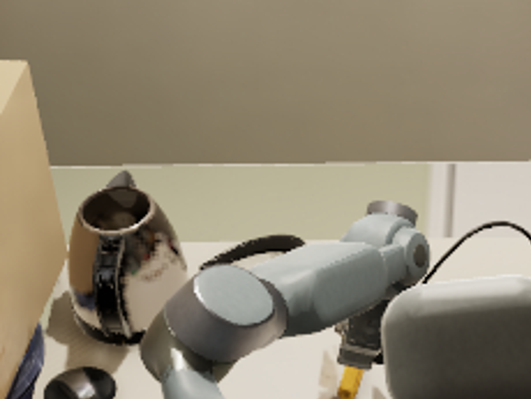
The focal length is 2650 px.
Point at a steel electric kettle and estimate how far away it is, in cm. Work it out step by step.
Pixel: (116, 259)
Opposite edges: (71, 308), (168, 220)
Apparent size = sqrt((168 - 71)^2 + (308 - 220)^2) = 131 px
Physical size ≈ 17.3 cm
Distance = focal length * physical size / apparent size = 2650 * 17.3 / 131 = 350.0 cm
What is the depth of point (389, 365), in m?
2.224
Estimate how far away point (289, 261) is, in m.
2.790
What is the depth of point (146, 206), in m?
3.348
